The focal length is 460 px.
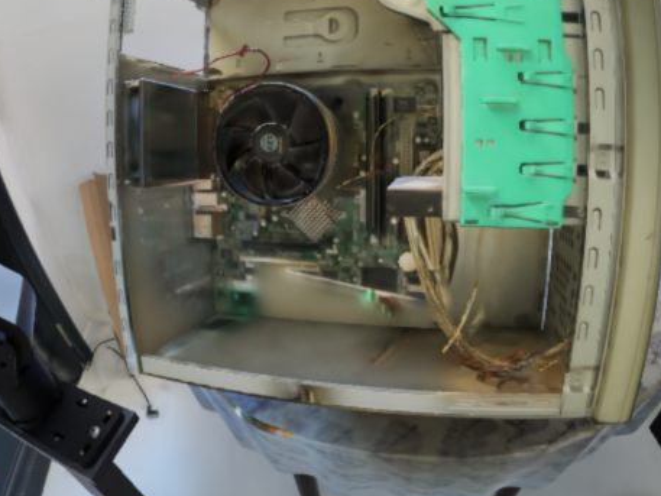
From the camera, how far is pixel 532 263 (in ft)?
1.333

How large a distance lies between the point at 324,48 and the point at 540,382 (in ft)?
1.164

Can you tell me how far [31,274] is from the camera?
105.6 cm

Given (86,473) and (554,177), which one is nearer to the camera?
(554,177)

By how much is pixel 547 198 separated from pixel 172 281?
0.328m

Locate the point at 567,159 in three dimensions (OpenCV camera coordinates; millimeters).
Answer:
(142, -51, 244)

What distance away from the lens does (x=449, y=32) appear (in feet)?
0.808

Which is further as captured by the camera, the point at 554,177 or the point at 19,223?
the point at 19,223

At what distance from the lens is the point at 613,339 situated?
0.248m

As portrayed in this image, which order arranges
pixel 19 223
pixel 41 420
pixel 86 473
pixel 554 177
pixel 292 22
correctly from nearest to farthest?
pixel 554 177 → pixel 86 473 → pixel 41 420 → pixel 292 22 → pixel 19 223

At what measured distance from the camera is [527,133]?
0.802 ft

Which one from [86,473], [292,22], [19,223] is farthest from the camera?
[19,223]

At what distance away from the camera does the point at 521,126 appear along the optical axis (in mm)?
240

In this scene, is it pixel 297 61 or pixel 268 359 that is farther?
pixel 297 61

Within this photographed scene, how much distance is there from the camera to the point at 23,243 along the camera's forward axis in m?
1.027

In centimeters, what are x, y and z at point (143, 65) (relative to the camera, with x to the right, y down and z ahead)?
(-15.9, -15.1, 34.0)

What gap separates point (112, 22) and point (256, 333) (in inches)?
12.11

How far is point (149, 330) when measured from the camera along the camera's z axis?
37.8 centimetres

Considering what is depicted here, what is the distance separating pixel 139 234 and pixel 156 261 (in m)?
0.035

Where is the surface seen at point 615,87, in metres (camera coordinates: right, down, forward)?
(0.170, -0.093, 0.223)

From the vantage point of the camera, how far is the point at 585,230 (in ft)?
0.802

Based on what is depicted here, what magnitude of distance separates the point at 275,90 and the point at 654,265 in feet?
1.004

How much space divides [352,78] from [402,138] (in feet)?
0.243
